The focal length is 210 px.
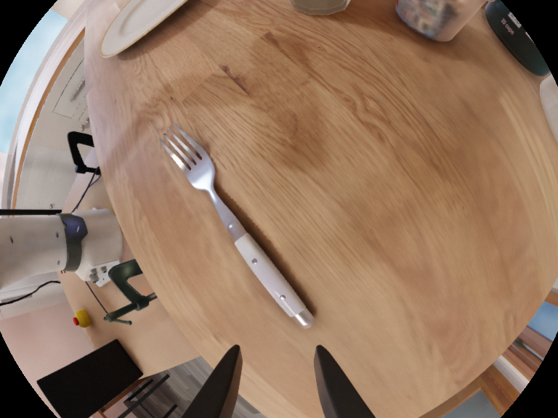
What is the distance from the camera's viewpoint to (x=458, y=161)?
0.405ft

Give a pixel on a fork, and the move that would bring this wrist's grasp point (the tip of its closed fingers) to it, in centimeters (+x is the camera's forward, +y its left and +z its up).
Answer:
(197, 175), offset (7.3, 6.8, 10.7)

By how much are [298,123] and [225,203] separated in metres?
0.085

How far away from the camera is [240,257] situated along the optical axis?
160mm

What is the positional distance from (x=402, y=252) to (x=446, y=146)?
93 millimetres

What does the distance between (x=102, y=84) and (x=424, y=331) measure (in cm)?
53.0

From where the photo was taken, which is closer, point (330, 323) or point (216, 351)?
point (330, 323)

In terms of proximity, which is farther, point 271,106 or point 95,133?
point 95,133

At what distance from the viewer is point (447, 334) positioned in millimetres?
121

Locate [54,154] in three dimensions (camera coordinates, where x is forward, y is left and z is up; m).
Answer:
(0.619, 1.187, 0.286)

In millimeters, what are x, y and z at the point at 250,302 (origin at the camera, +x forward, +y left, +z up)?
(158, 23, -77)

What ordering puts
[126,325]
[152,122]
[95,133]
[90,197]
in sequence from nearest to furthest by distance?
[152,122] < [95,133] < [126,325] < [90,197]

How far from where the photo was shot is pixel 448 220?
0.414 ft

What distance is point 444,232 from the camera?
12.7 cm

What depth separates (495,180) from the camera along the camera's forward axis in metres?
0.114

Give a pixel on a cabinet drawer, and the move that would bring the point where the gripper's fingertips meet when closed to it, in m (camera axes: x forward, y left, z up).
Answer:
(66, 106), offset (0.423, 0.970, 0.547)

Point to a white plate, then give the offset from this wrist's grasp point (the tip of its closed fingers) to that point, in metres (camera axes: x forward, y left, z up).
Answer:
(142, 15), offset (0.105, 0.240, 0.419)

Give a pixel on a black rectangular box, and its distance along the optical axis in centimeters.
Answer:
(111, 361), 32.0 centimeters

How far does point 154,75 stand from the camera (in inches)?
7.36

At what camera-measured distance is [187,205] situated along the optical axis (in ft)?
0.560

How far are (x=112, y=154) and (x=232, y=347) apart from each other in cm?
25.5
